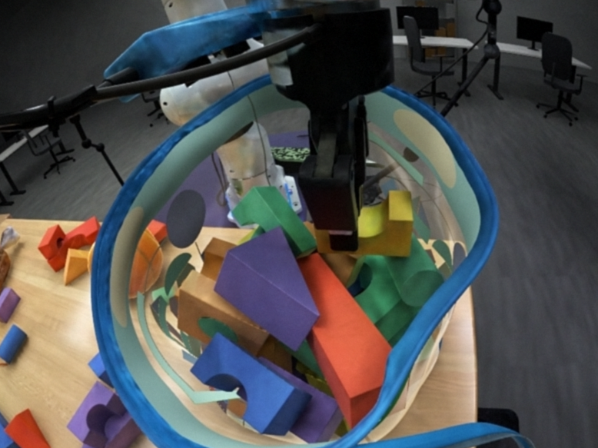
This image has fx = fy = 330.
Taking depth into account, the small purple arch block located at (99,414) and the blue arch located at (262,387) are 274 mm apart.
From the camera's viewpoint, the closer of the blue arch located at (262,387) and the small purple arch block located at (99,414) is the blue arch.
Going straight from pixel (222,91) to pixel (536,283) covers 1877 mm.
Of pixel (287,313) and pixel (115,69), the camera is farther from pixel (287,313).
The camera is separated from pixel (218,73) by 112 mm.
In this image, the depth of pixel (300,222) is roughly 307 mm.
